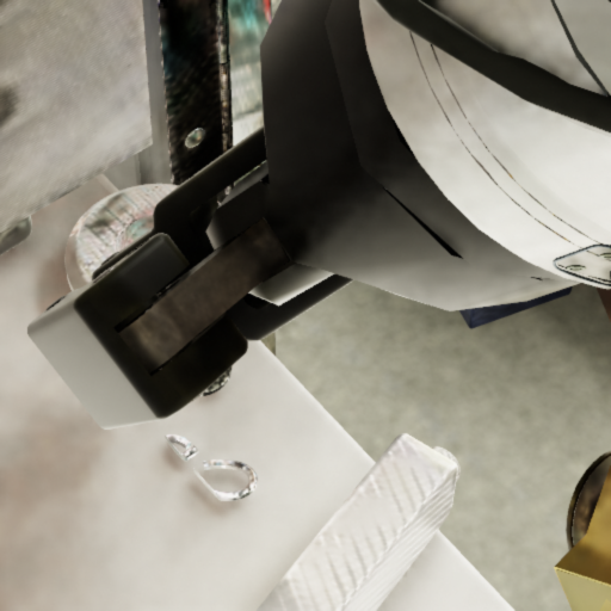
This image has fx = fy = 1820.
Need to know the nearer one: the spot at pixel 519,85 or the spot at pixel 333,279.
spot at pixel 519,85
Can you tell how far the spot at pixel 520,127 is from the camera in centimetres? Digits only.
23.8
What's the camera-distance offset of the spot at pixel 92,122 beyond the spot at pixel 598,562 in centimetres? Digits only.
12.9
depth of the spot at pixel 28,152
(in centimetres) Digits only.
39.7
